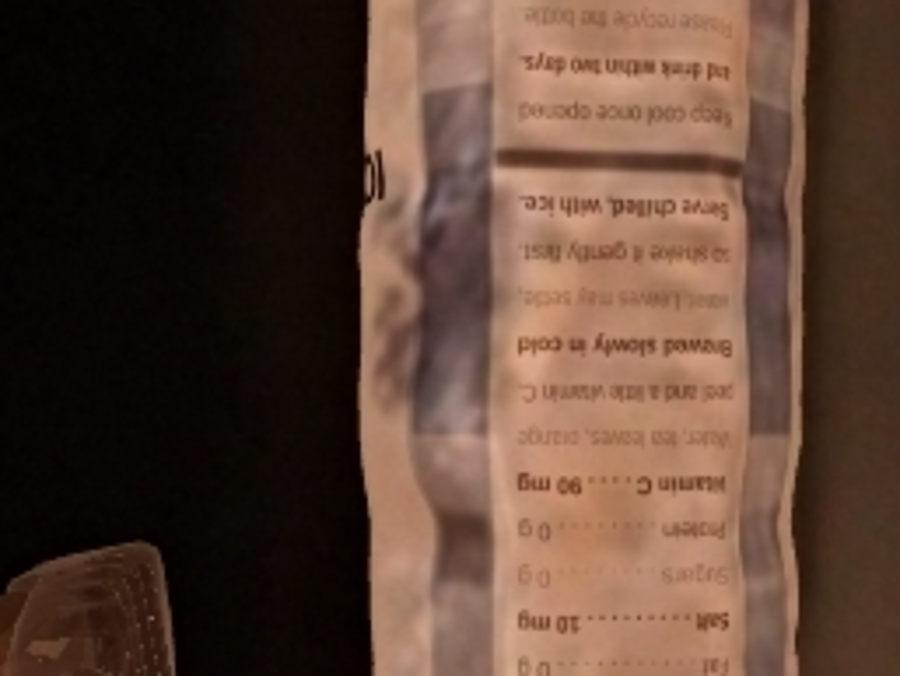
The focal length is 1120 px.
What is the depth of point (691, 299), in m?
0.14
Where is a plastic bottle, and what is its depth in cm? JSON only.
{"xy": [642, 306], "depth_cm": 14.1}
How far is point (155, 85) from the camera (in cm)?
20.4
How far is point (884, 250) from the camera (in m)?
0.20
